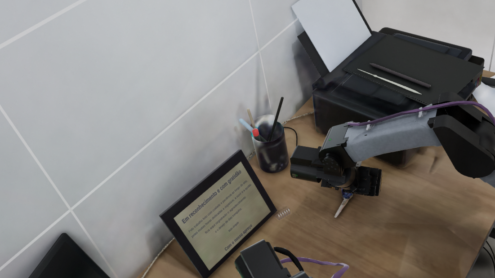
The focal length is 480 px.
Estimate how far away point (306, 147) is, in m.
1.00
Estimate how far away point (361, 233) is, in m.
1.08
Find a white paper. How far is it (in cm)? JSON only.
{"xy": [330, 7], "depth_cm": 134.4}
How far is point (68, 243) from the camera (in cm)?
90.4
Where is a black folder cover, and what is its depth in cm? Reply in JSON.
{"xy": [439, 77], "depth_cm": 122.2}
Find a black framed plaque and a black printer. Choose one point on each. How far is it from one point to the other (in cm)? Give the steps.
Black framed plaque: at (215, 217), depth ≈ 106.2 cm
Black printer: at (329, 97), depth ≈ 124.5 cm
Gap across the image ≈ 38.6 cm
Depth gap = 124.5 - 106.2 = 18.3 cm
Total distance = sqrt(gap across the image^2 + depth gap^2) = sqrt(38.6^2 + 18.3^2) = 42.7 cm
